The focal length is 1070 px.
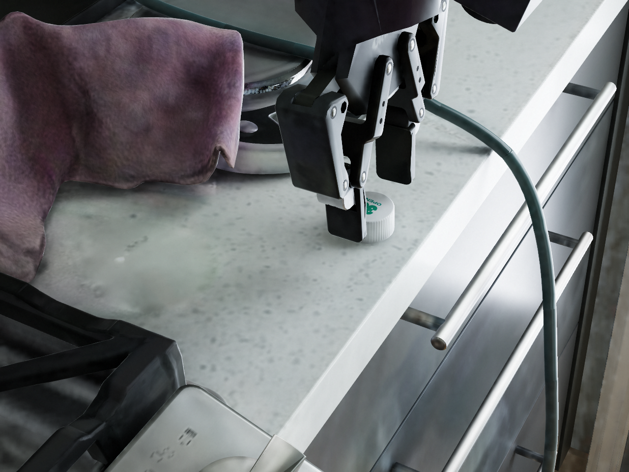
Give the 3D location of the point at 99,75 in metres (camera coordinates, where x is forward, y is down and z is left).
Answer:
(0.634, -0.095, 0.127)

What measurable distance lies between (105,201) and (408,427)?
0.287m

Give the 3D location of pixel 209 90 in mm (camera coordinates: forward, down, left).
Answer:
(647, -88, 64)

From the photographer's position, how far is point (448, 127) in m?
0.699

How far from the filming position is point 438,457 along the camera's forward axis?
2.903 feet

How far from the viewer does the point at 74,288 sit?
590mm

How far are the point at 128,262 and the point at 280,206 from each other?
0.097 m

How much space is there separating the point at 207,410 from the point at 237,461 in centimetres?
3.7

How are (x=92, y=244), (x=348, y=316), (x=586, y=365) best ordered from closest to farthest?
(x=348, y=316), (x=92, y=244), (x=586, y=365)

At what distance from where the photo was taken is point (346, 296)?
0.576m

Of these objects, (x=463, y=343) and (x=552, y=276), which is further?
(x=463, y=343)

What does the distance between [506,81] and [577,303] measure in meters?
0.561

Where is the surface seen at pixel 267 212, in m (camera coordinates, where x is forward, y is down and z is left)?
(0.636, -0.014, 0.028)

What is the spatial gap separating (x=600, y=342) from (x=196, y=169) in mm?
861

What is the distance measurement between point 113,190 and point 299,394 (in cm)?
20.9

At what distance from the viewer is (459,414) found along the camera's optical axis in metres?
0.906

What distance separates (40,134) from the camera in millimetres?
634

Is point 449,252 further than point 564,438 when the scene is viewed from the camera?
No

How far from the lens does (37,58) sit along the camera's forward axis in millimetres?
630

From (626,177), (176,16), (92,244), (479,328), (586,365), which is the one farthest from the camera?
(586,365)

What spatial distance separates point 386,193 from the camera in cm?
64.5

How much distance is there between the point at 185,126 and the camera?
0.640m

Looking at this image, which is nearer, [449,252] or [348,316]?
[348,316]
